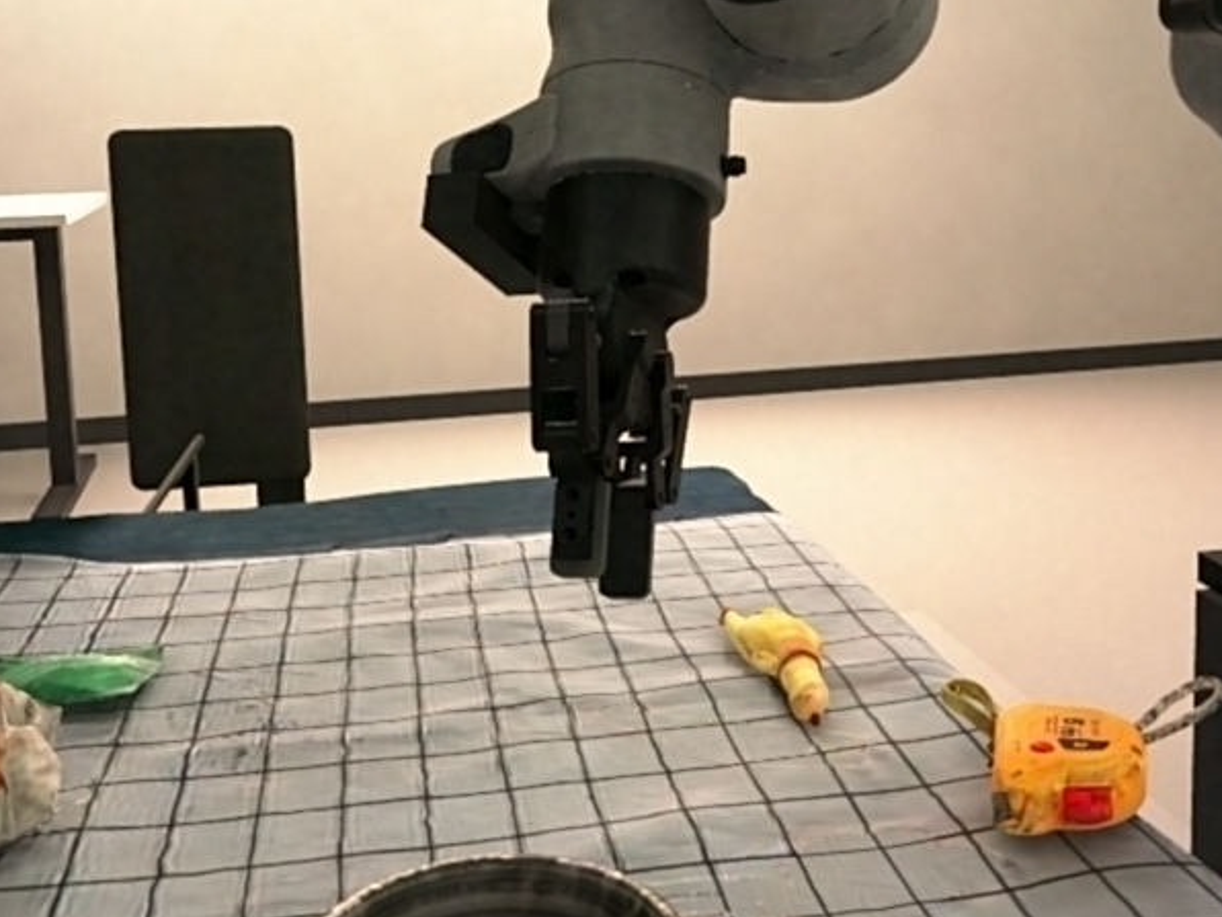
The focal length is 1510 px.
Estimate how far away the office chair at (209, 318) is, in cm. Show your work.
True span ≈ 44.4 cm
Opposite edges: (199, 127), (219, 485)
Span in pixels = √((219 - 199)² + (485 - 127)²) = 359 px
Depth = focal length × true span / span in pixels = 1510 × 44.4 / 359 = 186.8 cm
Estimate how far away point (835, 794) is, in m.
0.703
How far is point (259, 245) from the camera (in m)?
1.862
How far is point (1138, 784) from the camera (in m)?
0.662
